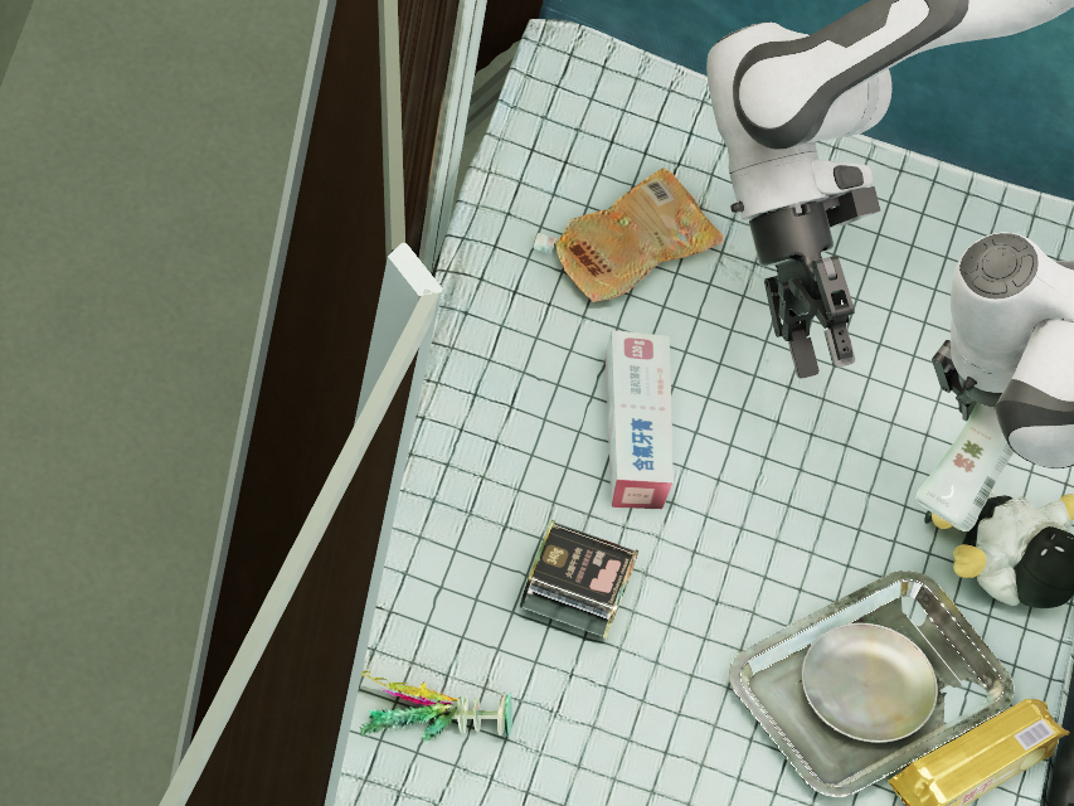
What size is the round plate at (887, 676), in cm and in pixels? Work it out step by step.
Actual size ~ 13.2 cm
Opposite edges: (802, 683), (936, 683)
Size in the image = 936 - 802 = 134 px
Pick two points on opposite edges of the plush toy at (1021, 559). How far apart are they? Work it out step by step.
Actual size ~ 10.9 cm
Opposite edges: (1019, 603), (1024, 497)
Size in the image = sqrt((1024 - 1019)**2 + (603 - 497)**2) = 106 px
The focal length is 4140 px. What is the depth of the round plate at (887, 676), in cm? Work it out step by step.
Depth = focal length * actual size / size in the image = 4140 * 13.2 / 134 = 407.8 cm
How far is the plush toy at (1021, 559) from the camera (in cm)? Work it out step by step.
Depth = focal length * actual size / size in the image = 4140 * 10.9 / 106 = 425.7 cm
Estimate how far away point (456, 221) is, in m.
4.240
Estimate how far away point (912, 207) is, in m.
4.351
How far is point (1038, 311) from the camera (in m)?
3.712
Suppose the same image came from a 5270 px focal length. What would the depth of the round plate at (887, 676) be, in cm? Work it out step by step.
Depth = focal length * actual size / size in the image = 5270 * 13.2 / 134 = 519.1 cm
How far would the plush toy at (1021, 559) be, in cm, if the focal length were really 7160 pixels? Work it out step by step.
Depth = focal length * actual size / size in the image = 7160 * 10.9 / 106 = 736.3 cm
